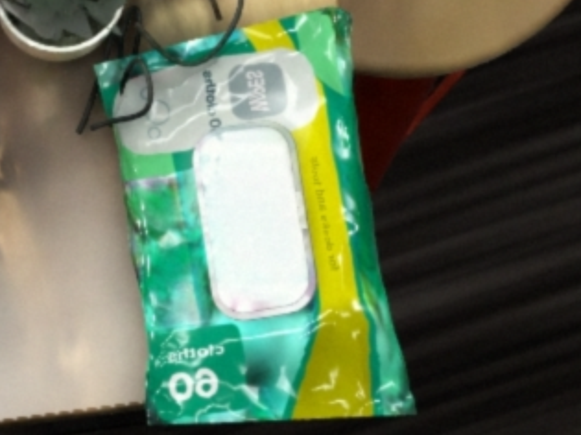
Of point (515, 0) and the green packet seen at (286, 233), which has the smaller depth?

green packet seen at (286, 233)

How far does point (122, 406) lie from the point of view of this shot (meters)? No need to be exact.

1.9

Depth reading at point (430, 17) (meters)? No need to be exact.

2.3

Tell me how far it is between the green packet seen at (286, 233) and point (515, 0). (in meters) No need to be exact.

0.5

